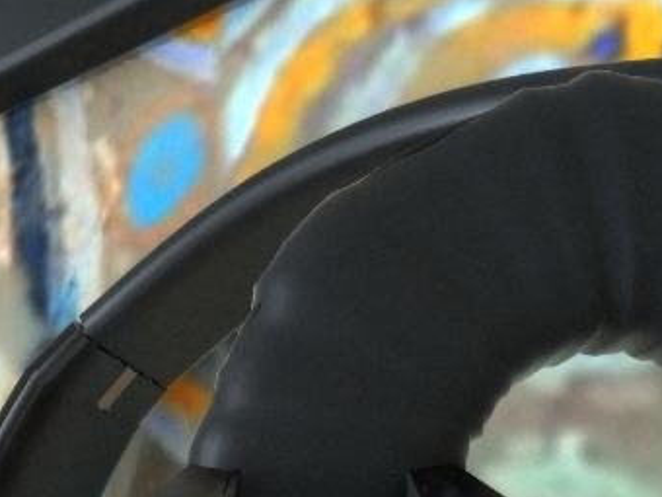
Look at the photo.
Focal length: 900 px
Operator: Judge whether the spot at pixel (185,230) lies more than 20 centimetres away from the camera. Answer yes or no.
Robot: no
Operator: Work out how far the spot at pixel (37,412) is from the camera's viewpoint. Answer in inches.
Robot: 6.1 inches
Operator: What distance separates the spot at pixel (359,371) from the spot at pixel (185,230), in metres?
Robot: 0.090 metres
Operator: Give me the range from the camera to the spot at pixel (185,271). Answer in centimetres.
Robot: 15.8 centimetres
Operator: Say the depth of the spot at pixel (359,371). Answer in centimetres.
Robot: 7.4 centimetres
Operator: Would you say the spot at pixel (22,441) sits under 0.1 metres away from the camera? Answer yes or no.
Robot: no
